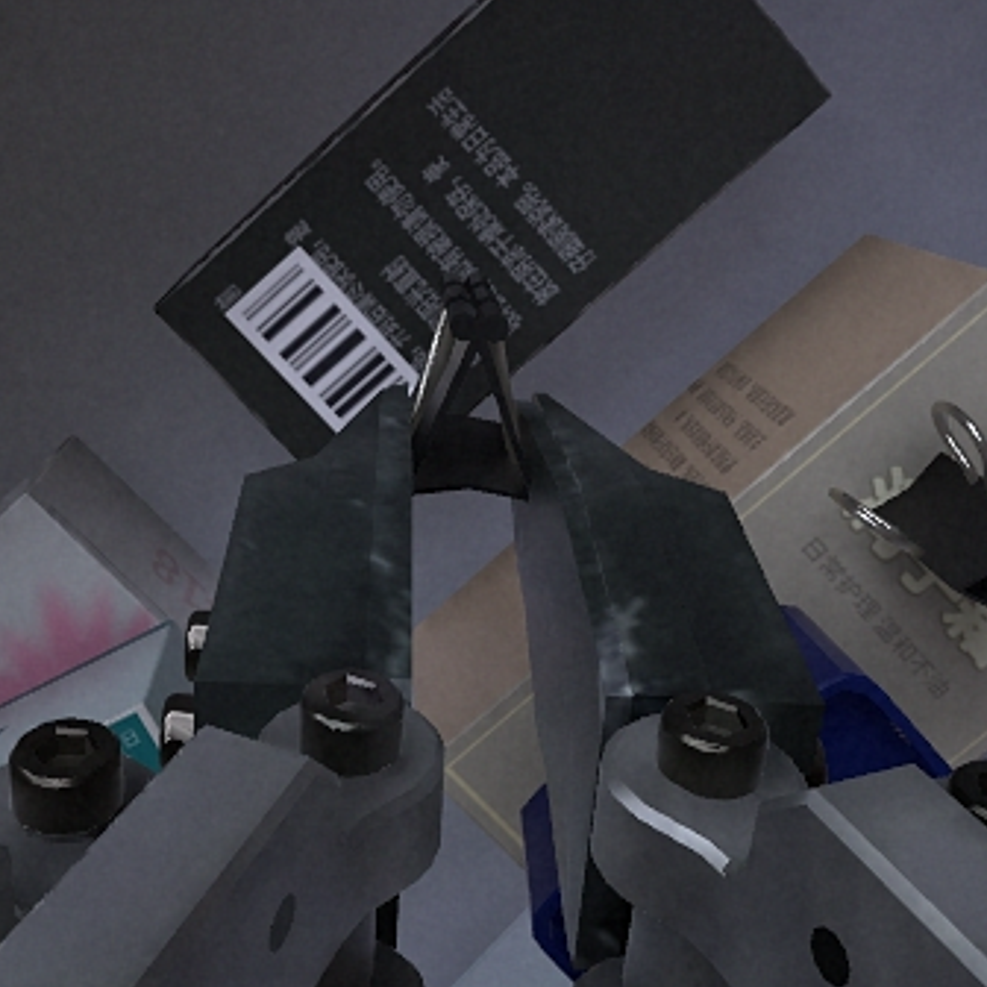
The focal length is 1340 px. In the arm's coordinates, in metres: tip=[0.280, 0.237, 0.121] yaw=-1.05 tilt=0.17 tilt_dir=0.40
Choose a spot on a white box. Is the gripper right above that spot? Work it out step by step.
White box: at (86, 539)
Spot straight below the gripper: (439, 347)
Error right in the picture ~ -0.046 m
Error up in the picture ~ -0.030 m
Picture right, in the arm's axes = (cos(yaw), sin(yaw)) = (cos(-1.05), sin(-1.05)) = (0.498, -0.867)
Picture up, in the arm's axes = (-sin(yaw), cos(yaw)) = (0.867, 0.498)
Move = error right * picture right + error up * picture up = -0.046 * (0.498, -0.867) + (-0.030) * (0.867, 0.498) = (-0.049, 0.025) m
Goal = tip + move = (0.280, 0.237) + (-0.049, 0.025) = (0.231, 0.262) m
Distance to move = sqrt((-0.049)**2 + 0.025**2) = 0.055 m
Lined up (within 0.02 m)? 0.055 >= 0.02, so no
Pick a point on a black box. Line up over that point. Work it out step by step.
Black box: at (594, 45)
Spot straight below the gripper: (439, 347)
Error right in the picture ~ 0.016 m
Error up in the picture ~ 0.037 m
Picture right, in the arm's axes = (cos(yaw), sin(yaw)) = (cos(-1.05), sin(-1.05)) = (0.498, -0.867)
Picture up, in the arm's axes = (-sin(yaw), cos(yaw)) = (0.867, 0.498)
Move = error right * picture right + error up * picture up = 0.016 * (0.498, -0.867) + 0.037 * (0.867, 0.498) = (0.040, 0.005) m
Goal = tip + move = (0.280, 0.237) + (0.040, 0.005) = (0.320, 0.242) m
Distance to move = sqrt(0.040**2 + 0.005**2) = 0.040 m
Lined up to begin with (within 0.02 m)? 0.040 >= 0.02, so no
